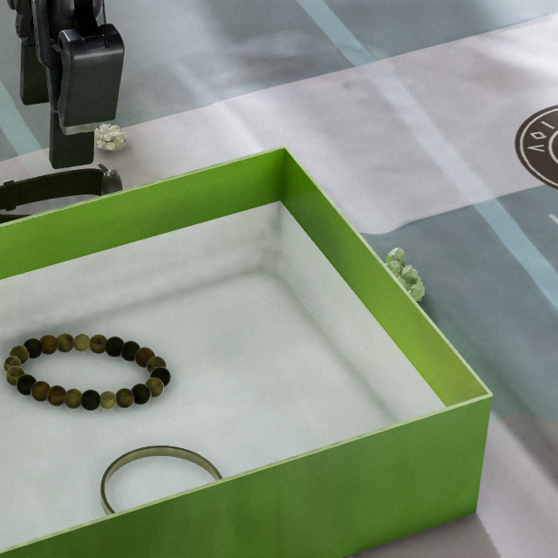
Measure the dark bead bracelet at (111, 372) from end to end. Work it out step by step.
True size ≈ 8.2 cm
Edges: (4, 369), (170, 374)
Size in pixels = √((170 − 4)² + (374 − 369)²) = 166 px
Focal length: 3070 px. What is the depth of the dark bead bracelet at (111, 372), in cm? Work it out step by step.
Distance from the camera = focal length × true size ÷ size in pixels = 3070 × 8.2 ÷ 166 = 151.7 cm
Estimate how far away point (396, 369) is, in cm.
150.1
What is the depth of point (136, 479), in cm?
147.2
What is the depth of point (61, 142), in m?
1.561
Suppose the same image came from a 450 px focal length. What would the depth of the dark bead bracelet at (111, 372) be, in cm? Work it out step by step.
Distance from the camera = focal length × true size ÷ size in pixels = 450 × 8.2 ÷ 166 = 22.2 cm
